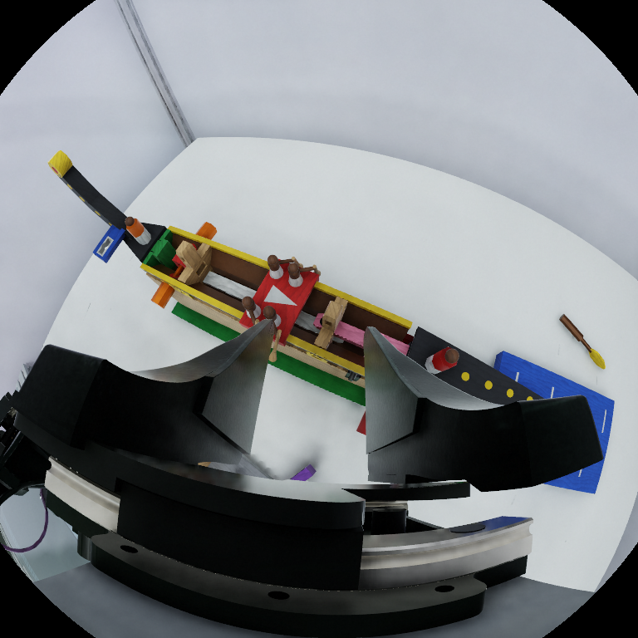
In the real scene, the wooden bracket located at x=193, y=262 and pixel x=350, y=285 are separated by 17.8 centimeters, point to point.
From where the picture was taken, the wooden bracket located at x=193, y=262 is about 22.1 centimeters away.
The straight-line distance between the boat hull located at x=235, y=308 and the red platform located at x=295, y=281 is 5.8 centimeters.
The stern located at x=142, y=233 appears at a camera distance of 21.9 centimeters.
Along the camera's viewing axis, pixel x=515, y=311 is 27.3 centimeters out.
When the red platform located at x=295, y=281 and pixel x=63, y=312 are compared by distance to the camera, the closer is the red platform located at x=295, y=281.
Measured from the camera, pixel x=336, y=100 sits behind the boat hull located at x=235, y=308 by 13.4 centimeters.
